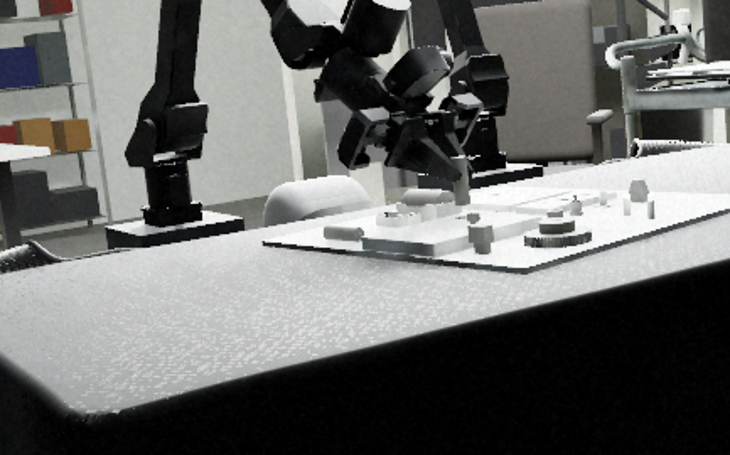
[request] Checking: how far is the spot at column 365, row 349 from my camera right now?
A: 48.7cm
B: 78.5cm
[reply] B
[request] Please determine whether the spot at column 184, row 272 is closer to the camera than the spot at column 371, row 427.
A: Yes
B: No
[reply] B
[request] How much distance lies between the spot at column 444, row 327 and the spot at column 316, row 258, point to point?
A: 22.6cm
B: 36.2cm
[reply] B
[request] Please give distance of the spot at column 98, row 329 from the spot at column 184, row 272.
A: 23.2cm
B: 49.8cm
[reply] A
[request] What's the distance between the spot at column 616, row 403 and the spot at column 365, row 349?
A: 22.3cm
B: 5.9cm
C: 11.4cm
[reply] A
[request] Distance of the spot at column 316, row 258 from the lens?
A: 116.2cm
B: 207.8cm
[reply] A
[request] I'd like the distance from the camera to the spot at column 98, row 329.
A: 380.0cm
B: 46.3cm
C: 93.3cm
D: 188.3cm
[reply] C
[request] depth of the spot at column 444, row 327
A: 81.8cm
B: 167.7cm
[reply] A
